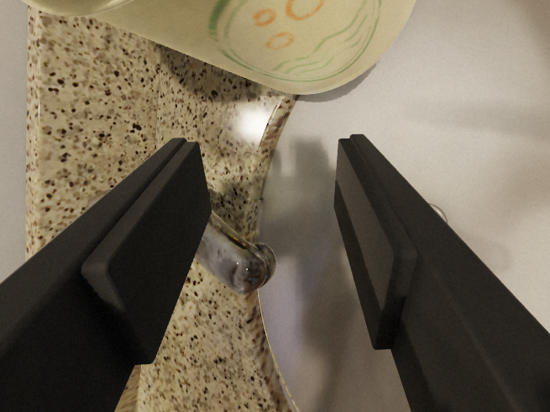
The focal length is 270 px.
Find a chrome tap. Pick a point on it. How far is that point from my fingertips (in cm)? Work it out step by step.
Where the fingertips would meet: pixel (270, 176), depth ≈ 7.4 cm
Chrome tap: pixel (239, 256), depth ≈ 15.2 cm
Ahead = object depth - fingertip depth = 15.2 - 7.4 = 7.8 cm
Right of the fingertips ≈ -2.7 cm
Down from the fingertips ≈ 4.8 cm
Total distance = sqrt(ahead^2 + right^2 + down^2) = sqrt(7.8^2 + (-2.7)^2 + 4.8^2) = 9.5 cm
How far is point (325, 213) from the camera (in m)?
0.348
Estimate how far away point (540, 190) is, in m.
0.269
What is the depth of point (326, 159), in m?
0.326
